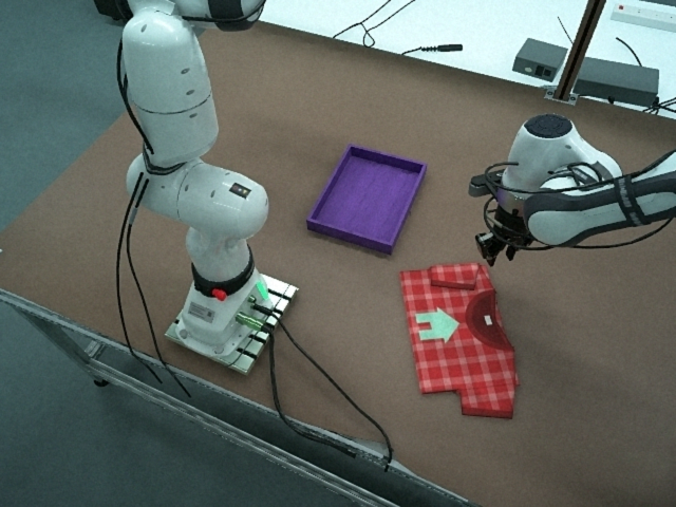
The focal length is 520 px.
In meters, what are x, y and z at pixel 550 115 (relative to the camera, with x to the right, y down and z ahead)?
(0.339, -0.220, 0.830)

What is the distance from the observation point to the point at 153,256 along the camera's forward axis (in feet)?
4.168

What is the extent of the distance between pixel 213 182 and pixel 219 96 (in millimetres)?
883

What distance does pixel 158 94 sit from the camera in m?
0.687

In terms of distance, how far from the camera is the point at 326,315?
1.157 m

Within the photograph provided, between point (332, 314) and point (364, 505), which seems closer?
point (332, 314)

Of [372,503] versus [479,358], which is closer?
[479,358]

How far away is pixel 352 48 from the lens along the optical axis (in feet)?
5.674

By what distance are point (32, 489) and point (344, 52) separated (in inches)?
68.76

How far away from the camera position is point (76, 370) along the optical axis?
1.915 m

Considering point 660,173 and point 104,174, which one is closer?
point 660,173

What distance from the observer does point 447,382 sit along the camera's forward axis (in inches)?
41.24

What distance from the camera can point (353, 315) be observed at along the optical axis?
1.155 metres

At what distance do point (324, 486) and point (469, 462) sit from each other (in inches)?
26.11

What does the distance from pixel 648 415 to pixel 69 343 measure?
158.8 cm

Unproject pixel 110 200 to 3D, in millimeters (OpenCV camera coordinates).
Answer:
(-604, -142, 1382)

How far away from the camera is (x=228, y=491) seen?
165.4 centimetres
